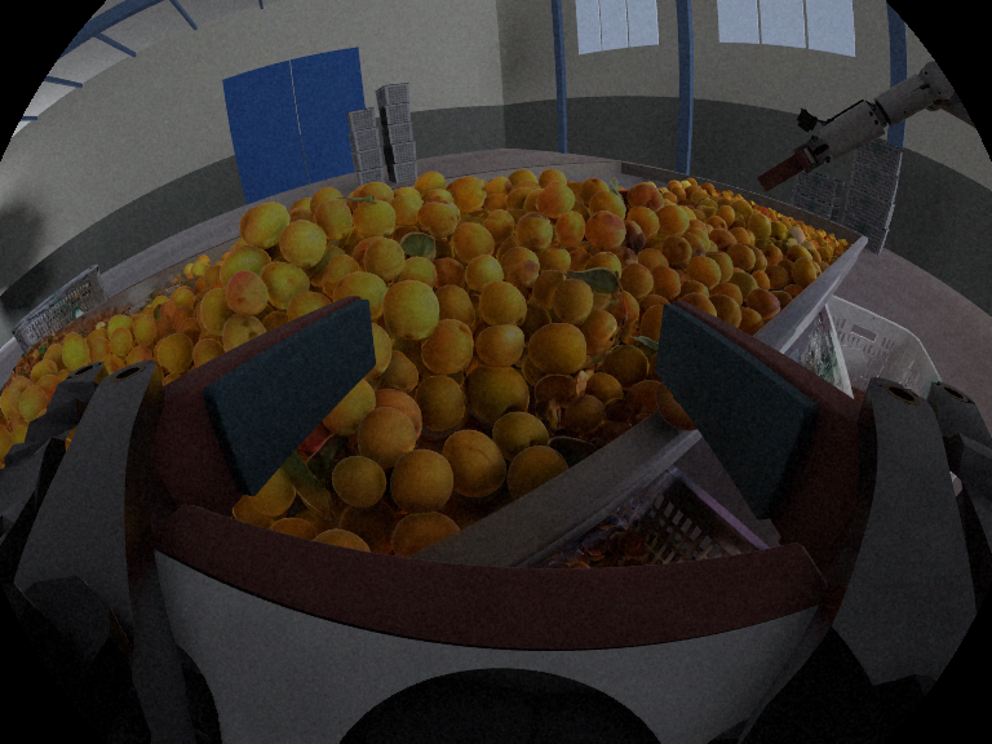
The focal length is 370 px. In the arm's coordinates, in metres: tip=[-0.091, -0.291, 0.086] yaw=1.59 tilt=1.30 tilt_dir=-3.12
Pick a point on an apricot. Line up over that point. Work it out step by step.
Apricot: pixel (463, 450)
Going straight down, the gripper lands at: (522, 539)
Gap right in the picture: about -0.034 m
Gap up in the picture: about 0.039 m
Picture right, in the arm's axes = (cos(yaw), sin(yaw)) = (cos(1.59), sin(1.59)) = (-0.019, 1.000)
Picture up, in the arm's axes = (-sin(yaw), cos(yaw)) = (-1.000, -0.019)
Move = gap right * picture right + gap up * picture up = -0.034 * (-0.019, 1.000) + 0.039 * (-1.000, -0.019) = (-0.038, -0.035) m
New position = tip + move = (-0.091, -0.291) + (-0.038, -0.035) = (-0.129, -0.326) m
Distance to move = sqrt((-0.038)^2 + (-0.035)^2) = 0.052 m
Lined up already (within 0.02 m)? 0.052 >= 0.02, so no
